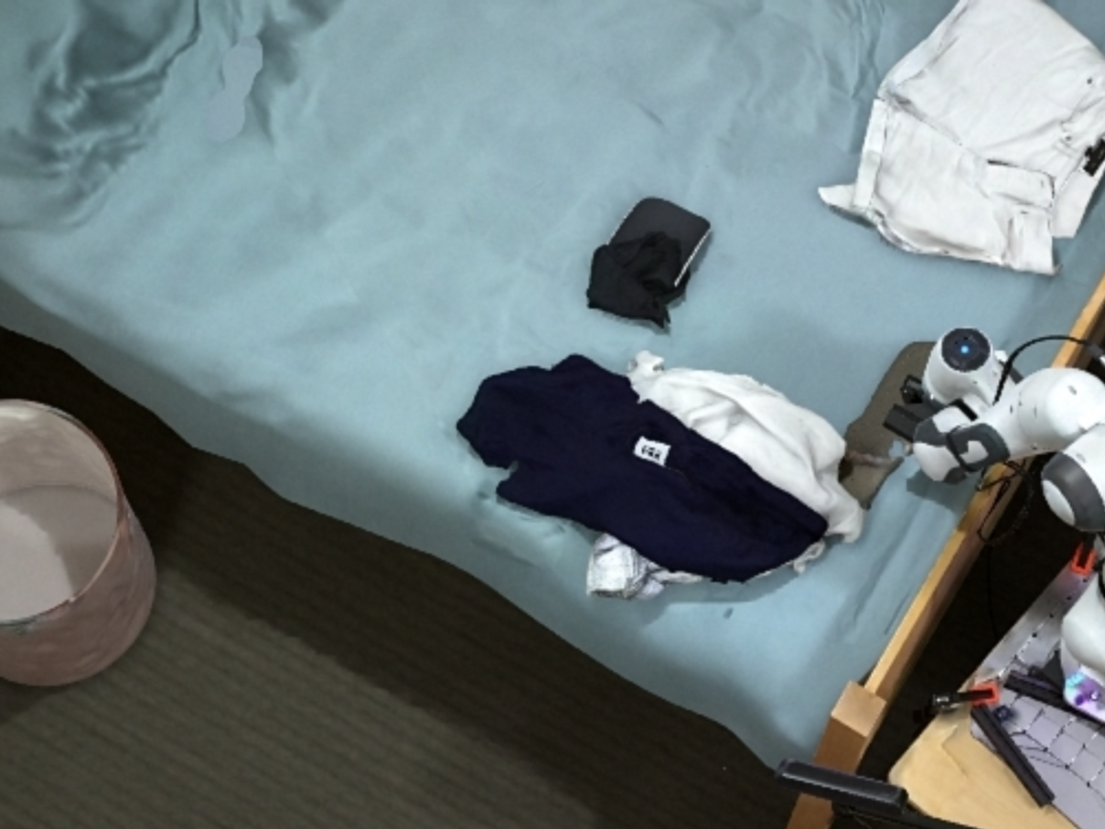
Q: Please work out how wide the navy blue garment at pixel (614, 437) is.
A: The navy blue garment at pixel (614, 437) is approximately 0.20 metres in width.
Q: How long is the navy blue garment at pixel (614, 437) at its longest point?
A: Measured along its longest side, the navy blue garment at pixel (614, 437) is about 0.55 metres.
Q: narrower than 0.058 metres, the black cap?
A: Nope.
